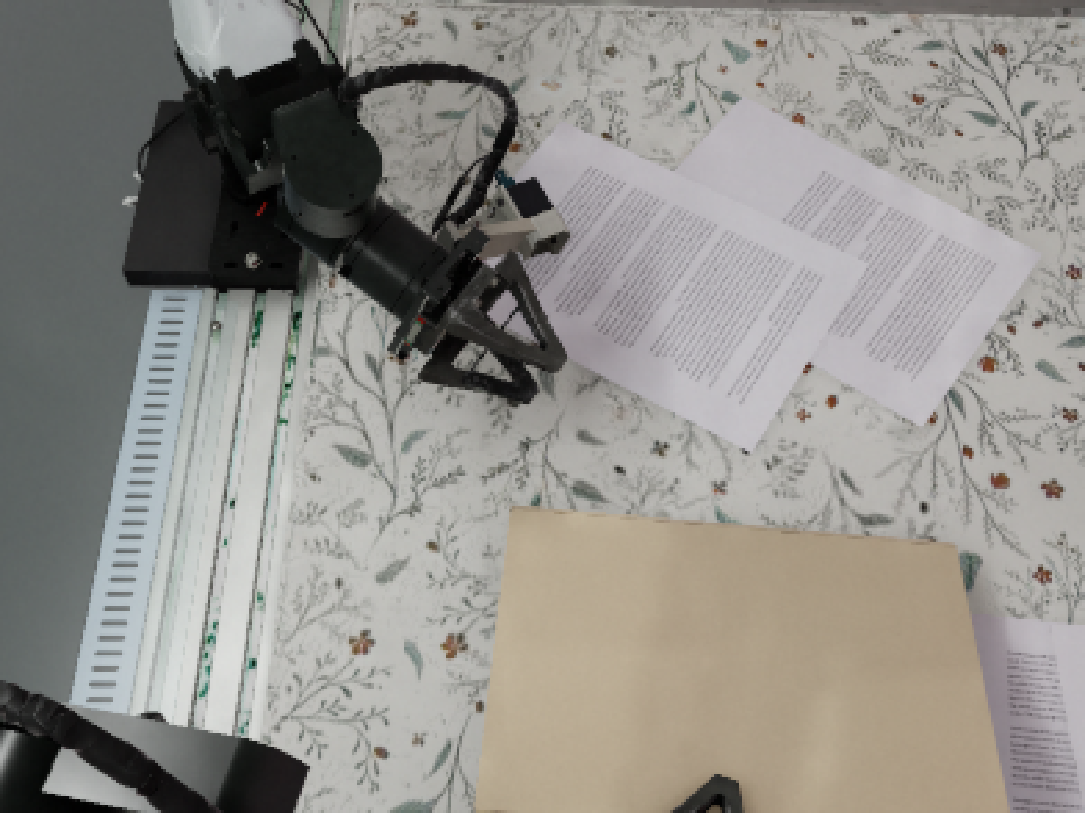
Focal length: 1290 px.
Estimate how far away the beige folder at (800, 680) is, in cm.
81.0
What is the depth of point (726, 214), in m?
1.076
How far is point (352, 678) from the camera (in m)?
0.871
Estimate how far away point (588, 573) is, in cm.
84.5
